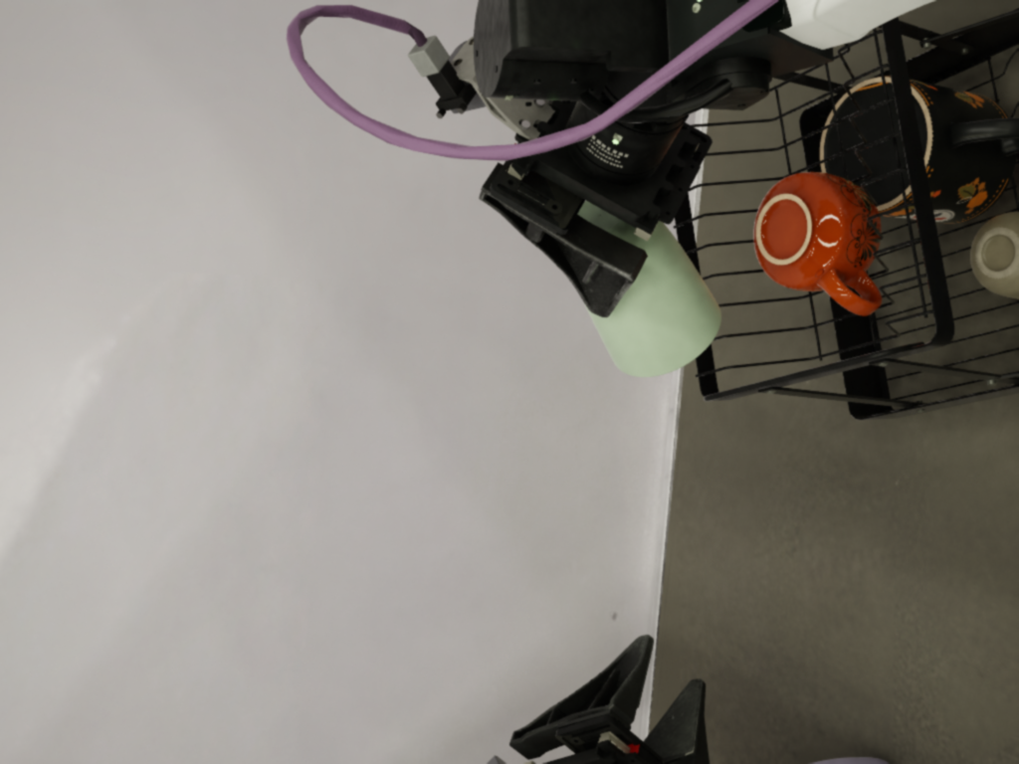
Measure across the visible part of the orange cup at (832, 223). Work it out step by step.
True size ≈ 8.0 cm
Endpoints: (806, 291), (849, 181)
Size in pixels = sqrt((849 - 806)^2 + (291 - 181)^2) = 118 px
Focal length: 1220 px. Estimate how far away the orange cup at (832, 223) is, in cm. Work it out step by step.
Distance = focal length * true size / size in pixels = 1220 * 8.0 / 118 = 82.7 cm
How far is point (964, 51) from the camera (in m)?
0.944
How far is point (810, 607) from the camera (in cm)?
114.4
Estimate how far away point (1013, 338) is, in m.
0.977
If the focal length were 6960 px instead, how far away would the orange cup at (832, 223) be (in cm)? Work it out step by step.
Distance = focal length * true size / size in pixels = 6960 * 8.0 / 118 = 471.9 cm
